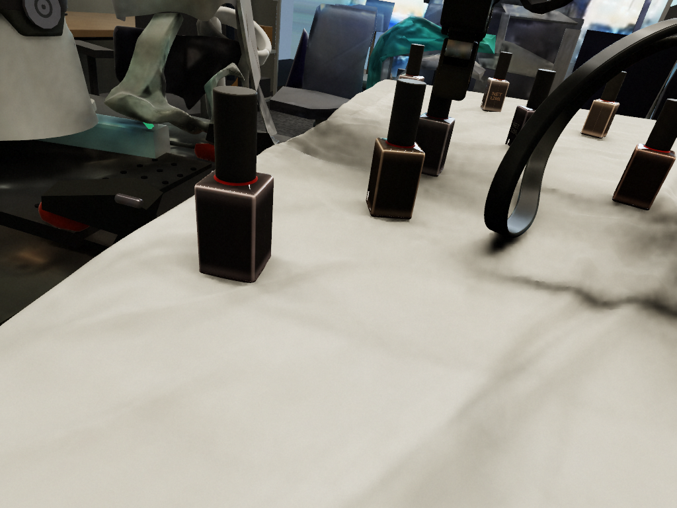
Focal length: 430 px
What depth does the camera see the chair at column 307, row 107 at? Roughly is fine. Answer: 2.08 meters from the camera.
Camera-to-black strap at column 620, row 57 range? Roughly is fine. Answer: Roughly 0.16 meters.
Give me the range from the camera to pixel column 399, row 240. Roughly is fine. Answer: Roughly 0.24 meters from the viewpoint.
